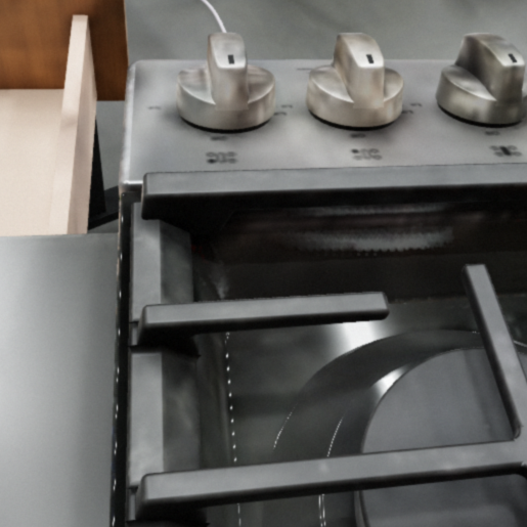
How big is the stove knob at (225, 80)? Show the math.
Physical size ≈ 5.1 cm
Endpoints: (225, 33), (225, 133)
Size in the image = 133 - 33 = 100 px
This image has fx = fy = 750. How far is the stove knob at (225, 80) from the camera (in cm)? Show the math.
Depth = focal length · physical size / size in the image = 750 · 5.1 / 100 = 38.2 cm
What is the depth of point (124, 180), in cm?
32.5
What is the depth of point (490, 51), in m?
0.382
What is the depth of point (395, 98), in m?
0.377
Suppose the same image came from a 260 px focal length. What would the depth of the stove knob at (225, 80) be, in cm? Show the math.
Depth = focal length · physical size / size in the image = 260 · 5.1 / 100 = 13.3 cm
